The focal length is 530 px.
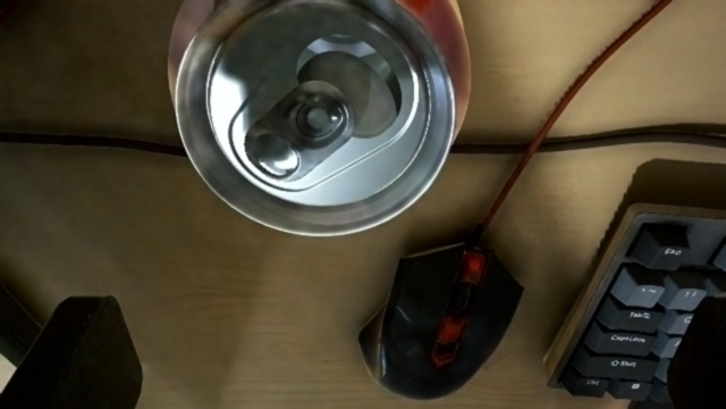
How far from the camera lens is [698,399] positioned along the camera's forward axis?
0.078 meters

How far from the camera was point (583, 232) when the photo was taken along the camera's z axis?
267 millimetres

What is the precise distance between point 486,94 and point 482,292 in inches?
3.82

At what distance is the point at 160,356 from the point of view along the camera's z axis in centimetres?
32.9

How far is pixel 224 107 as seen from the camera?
103 millimetres

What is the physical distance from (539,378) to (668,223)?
0.148m

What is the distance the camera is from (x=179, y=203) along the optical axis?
26.3 cm

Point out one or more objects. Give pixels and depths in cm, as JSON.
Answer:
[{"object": "mouse cable", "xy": [597, 61], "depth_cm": 21.4}, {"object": "keyboard cable", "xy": [708, 141], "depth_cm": 22.7}, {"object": "black mouse", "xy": [470, 317], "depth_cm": 26.2}]

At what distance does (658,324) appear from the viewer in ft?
0.830

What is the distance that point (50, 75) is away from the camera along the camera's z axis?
0.742ft

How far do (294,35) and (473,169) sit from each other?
0.166m

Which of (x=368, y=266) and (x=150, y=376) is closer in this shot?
(x=368, y=266)

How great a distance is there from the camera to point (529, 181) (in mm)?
251

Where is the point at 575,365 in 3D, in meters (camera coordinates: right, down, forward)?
(0.115, 0.087, 0.285)

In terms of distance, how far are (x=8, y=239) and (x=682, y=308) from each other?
33.8 cm

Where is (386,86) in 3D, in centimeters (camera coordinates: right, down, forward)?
(0.5, -2.4, 10.8)

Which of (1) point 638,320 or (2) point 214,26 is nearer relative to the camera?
(2) point 214,26

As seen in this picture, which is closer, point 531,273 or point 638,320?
point 638,320
